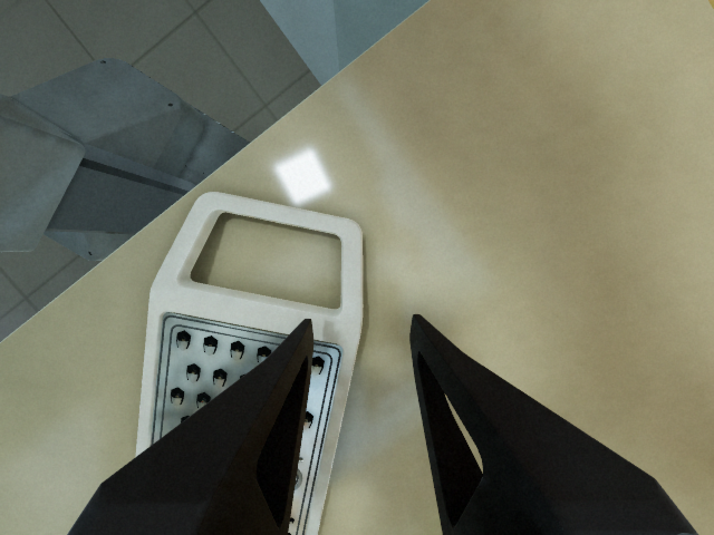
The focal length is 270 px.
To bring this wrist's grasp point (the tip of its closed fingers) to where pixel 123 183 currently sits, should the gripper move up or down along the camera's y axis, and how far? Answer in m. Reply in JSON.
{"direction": "up", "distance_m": 0.168}

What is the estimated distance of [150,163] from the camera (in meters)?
0.675

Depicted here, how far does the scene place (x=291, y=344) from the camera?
88 mm

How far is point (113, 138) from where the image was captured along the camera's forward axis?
1.944 feet

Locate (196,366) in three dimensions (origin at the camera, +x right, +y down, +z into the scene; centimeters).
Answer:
(-8.7, 5.3, 14.6)

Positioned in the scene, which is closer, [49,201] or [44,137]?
[44,137]

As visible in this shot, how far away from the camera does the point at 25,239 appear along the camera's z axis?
0.352 metres

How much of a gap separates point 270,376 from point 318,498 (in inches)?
5.40

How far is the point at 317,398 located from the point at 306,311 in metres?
0.050

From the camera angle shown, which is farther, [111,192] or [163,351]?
[111,192]

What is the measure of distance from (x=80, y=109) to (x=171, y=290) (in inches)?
29.55

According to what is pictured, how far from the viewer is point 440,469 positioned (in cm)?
8.2

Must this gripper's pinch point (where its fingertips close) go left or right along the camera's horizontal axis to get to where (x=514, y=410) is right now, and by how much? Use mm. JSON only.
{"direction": "right", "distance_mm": 30}

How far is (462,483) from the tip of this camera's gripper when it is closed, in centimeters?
5.9

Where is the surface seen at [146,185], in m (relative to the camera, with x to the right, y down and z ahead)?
(-0.390, -0.152, 0.502)

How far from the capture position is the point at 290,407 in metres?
0.095

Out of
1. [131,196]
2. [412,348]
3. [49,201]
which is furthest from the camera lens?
[131,196]

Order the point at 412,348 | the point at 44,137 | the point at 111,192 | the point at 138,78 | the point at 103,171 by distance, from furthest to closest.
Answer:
the point at 138,78
the point at 111,192
the point at 103,171
the point at 44,137
the point at 412,348

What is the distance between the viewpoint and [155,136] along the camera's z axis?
2.147 feet

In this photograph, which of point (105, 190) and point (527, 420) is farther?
point (105, 190)

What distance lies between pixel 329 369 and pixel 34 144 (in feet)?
1.415

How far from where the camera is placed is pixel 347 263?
0.146m

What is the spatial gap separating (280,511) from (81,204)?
1.787ft

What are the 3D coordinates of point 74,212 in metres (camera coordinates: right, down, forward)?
(-0.427, -0.083, 0.408)

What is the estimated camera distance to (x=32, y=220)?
13.70 inches

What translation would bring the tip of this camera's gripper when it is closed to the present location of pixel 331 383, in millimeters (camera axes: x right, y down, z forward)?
(-16, 38, 33)

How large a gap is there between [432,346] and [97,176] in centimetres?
55.3
